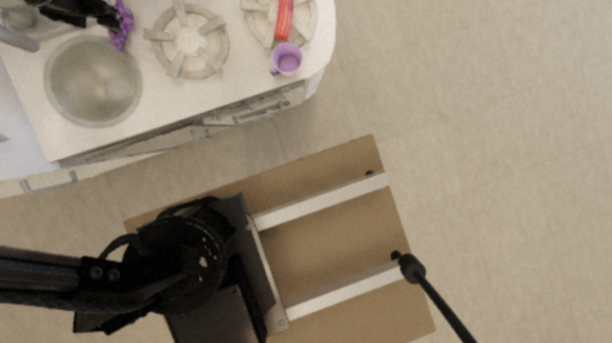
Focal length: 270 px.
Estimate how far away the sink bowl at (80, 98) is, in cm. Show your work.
Real size ≈ 16.2 cm
Edge pixels: (92, 34), (92, 128)
Size in the image = 128 - 34 = 94 px
Depth = focal length · real size / size in the image = 270 · 16.2 / 94 = 46.5 cm
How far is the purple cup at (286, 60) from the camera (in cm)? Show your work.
Real size ≈ 5.8 cm
Edge pixels: (286, 42), (286, 75)
Size in the image = 75 - 42 = 33 px
Depth = focal length · real size / size in the image = 270 · 5.8 / 33 = 47.5 cm
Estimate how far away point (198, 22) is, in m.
0.480
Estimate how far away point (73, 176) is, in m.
0.573
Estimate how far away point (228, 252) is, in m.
0.321
